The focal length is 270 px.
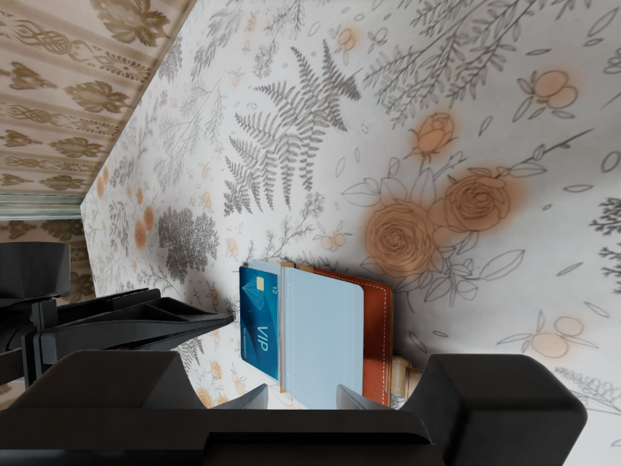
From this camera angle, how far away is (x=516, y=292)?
4.70 inches

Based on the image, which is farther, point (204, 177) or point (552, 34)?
point (204, 177)

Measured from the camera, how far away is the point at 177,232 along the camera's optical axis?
0.309m

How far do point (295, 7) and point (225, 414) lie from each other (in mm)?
230

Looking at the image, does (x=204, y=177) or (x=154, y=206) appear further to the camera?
(x=154, y=206)

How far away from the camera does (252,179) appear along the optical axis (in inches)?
8.76

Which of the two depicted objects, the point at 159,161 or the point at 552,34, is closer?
the point at 552,34

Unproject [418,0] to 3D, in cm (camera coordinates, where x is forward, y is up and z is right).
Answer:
(13.5, 11.6, 5.4)

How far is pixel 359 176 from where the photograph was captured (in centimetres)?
16.2

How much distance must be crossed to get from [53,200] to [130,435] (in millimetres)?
762

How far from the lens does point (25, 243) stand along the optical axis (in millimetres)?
237

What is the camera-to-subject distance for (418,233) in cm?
14.4

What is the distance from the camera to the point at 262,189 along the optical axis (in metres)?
0.216

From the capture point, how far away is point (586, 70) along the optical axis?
10.1 centimetres

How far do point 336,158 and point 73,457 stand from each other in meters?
0.164

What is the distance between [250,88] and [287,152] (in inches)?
2.64

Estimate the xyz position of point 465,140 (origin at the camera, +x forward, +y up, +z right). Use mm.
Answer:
(127, 44, 73)
